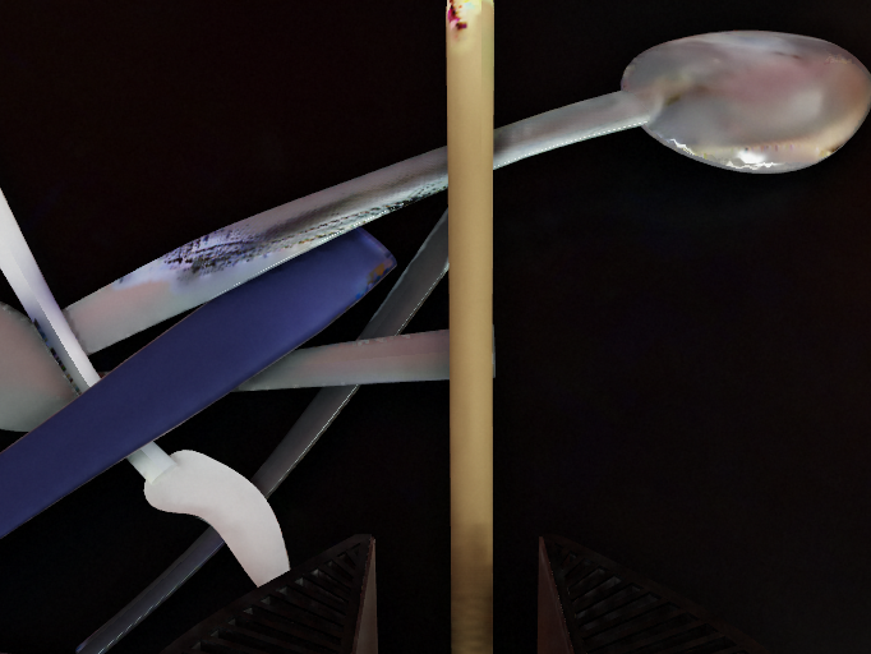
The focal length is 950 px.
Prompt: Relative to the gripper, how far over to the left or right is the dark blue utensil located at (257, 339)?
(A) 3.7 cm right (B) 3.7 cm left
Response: B

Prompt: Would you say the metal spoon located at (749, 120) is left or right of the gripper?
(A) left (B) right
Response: B

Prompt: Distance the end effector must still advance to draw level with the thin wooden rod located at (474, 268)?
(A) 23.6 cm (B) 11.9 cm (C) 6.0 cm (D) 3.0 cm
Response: D

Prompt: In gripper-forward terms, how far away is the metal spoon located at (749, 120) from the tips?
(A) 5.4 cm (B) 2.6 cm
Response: A

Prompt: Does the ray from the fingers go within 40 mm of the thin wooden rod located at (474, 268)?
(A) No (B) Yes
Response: A

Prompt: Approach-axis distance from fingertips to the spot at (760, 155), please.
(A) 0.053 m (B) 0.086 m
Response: A

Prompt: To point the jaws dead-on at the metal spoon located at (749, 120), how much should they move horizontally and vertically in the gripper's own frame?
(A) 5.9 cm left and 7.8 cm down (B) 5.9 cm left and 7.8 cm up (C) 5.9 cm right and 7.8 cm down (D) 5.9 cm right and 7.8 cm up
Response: D

